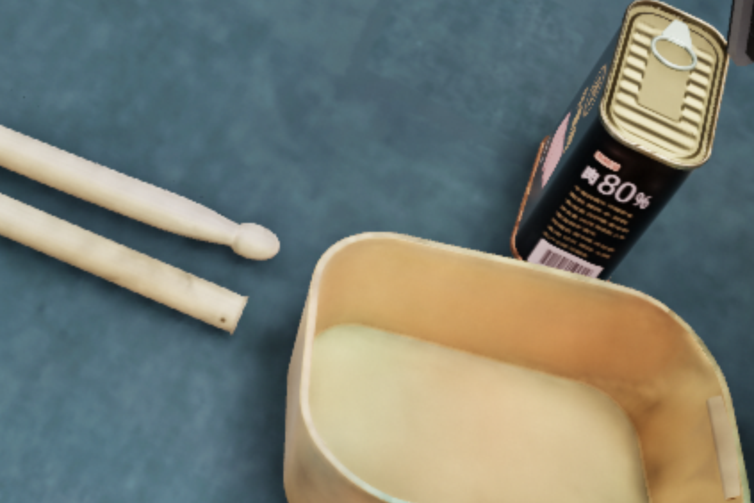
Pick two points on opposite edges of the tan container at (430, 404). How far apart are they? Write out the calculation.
True size ≈ 17.3 cm
Opposite edges: (287, 376), (746, 478)
Size in pixels = √((746 − 287)² + (478 − 376)²) = 470 px
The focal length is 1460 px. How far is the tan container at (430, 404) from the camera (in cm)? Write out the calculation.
Distance from the camera = focal length × true size ÷ size in pixels = 1460 × 17.3 ÷ 470 = 53.7 cm
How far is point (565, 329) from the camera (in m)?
0.578
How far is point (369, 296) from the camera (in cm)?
57.2
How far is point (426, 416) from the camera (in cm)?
56.3
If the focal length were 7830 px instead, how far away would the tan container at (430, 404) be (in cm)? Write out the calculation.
Distance from the camera = focal length × true size ÷ size in pixels = 7830 × 17.3 ÷ 470 = 288.2 cm
